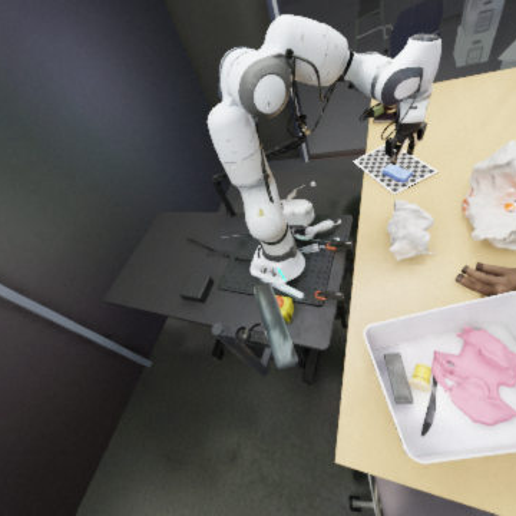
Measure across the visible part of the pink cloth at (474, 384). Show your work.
Real size ≈ 19.9 cm
Endpoints: (455, 406), (508, 348)
Size in pixels = √((508 − 455)² + (406 − 348)²) = 79 px
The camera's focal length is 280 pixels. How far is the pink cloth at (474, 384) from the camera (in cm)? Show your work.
Depth = focal length × real size ÷ size in pixels = 280 × 19.9 ÷ 79 = 70.5 cm
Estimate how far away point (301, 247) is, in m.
1.176
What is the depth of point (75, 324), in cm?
162.0
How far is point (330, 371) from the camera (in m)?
1.753
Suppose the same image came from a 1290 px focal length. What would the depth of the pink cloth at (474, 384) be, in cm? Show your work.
Depth = focal length × real size ÷ size in pixels = 1290 × 19.9 ÷ 79 = 324.9 cm
